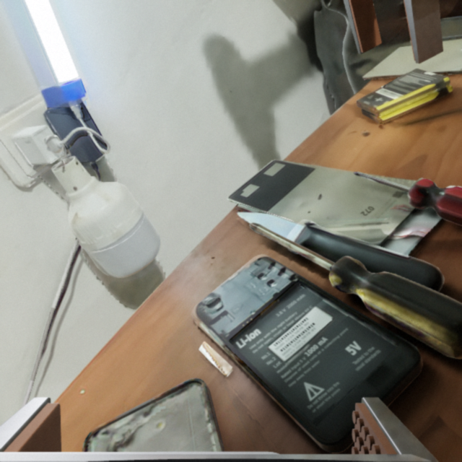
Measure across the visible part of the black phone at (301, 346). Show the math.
True size ≈ 5.9 cm
Edge pixels: (261, 387), (344, 303)
Size in pixels = sqrt((344 - 261)^2 + (387 - 303)^2) = 118 px
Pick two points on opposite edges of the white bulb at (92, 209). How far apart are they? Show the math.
True size ≈ 6.6 cm
Edge pixels: (69, 225), (126, 187)
Size in pixels = sqrt((126 - 69)^2 + (225 - 187)^2) = 69 px
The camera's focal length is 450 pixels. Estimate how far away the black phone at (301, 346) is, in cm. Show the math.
Depth = focal length * true size / size in pixels = 450 * 5.9 / 118 = 22.5 cm
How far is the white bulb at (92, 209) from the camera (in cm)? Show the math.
Depth = focal length * true size / size in pixels = 450 * 6.6 / 69 = 43.0 cm
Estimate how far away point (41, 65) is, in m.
0.415
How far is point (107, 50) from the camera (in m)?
0.517
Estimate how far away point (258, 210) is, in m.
0.344
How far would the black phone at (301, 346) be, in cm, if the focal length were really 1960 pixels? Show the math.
Depth = focal length * true size / size in pixels = 1960 * 5.9 / 118 = 98.0 cm
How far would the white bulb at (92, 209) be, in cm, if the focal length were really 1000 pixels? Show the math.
Depth = focal length * true size / size in pixels = 1000 * 6.6 / 69 = 95.7 cm
